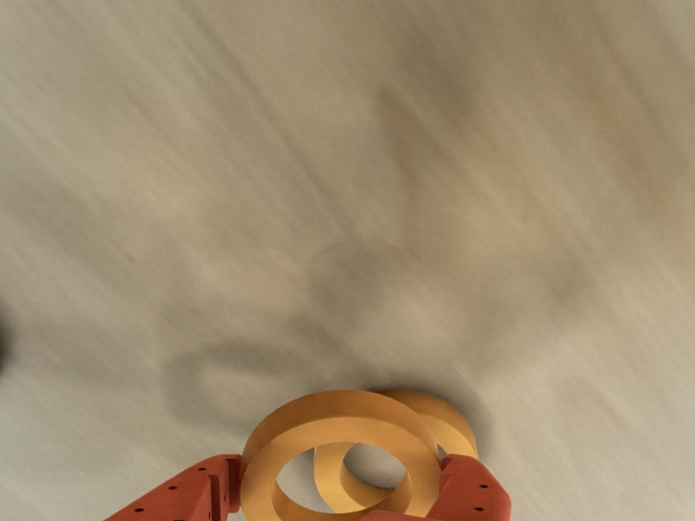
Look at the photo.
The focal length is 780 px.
(1) i need the depth for the surface at 165,403
Round it.
Solution: about 20 cm
(2) How far away does the surface at 584,371 sit from the point where this was shot? Round it.
Solution: about 19 cm
(3) Which sits further from the lens, the surface at 359,18 or the surface at 133,312?
Solution: the surface at 133,312
(4) Find the depth of the surface at 590,91. Round it.
Solution: about 15 cm
